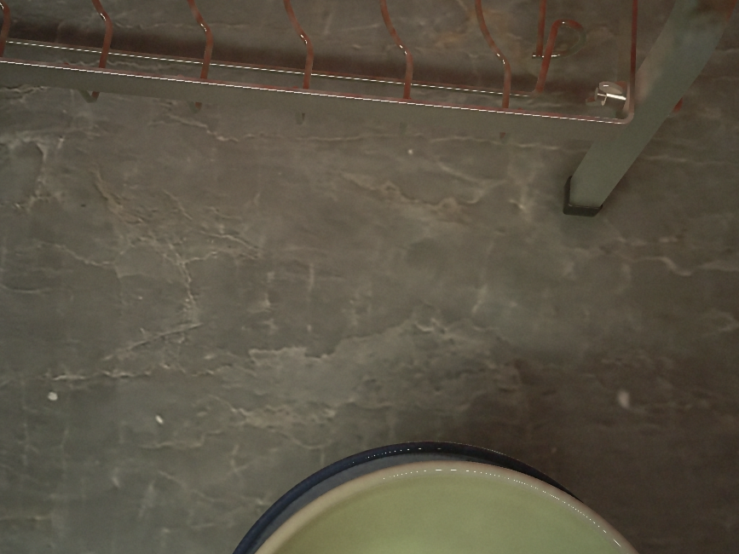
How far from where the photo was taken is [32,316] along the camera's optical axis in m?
0.32

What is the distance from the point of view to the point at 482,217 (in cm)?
33.7

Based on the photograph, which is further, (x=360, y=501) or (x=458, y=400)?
(x=458, y=400)

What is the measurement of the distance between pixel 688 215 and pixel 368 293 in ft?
0.42

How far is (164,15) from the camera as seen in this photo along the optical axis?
354mm

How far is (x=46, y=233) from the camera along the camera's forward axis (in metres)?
0.33

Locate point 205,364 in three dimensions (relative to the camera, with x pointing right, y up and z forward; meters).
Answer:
(-0.058, -0.031, 0.319)

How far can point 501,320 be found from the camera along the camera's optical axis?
326 millimetres

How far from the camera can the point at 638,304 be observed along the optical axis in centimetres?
33.0

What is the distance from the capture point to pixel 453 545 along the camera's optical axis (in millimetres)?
248

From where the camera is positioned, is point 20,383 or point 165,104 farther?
point 165,104

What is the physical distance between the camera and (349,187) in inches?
13.30

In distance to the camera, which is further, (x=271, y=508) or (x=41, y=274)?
(x=41, y=274)

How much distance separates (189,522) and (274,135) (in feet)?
0.48

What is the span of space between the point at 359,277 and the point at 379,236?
0.058 feet

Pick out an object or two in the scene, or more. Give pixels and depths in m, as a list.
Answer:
- silver dish rack (682, 32): 0.226 m

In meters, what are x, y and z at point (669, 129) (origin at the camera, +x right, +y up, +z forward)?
(0.118, 0.058, 0.349)

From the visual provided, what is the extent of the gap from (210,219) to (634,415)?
171 mm
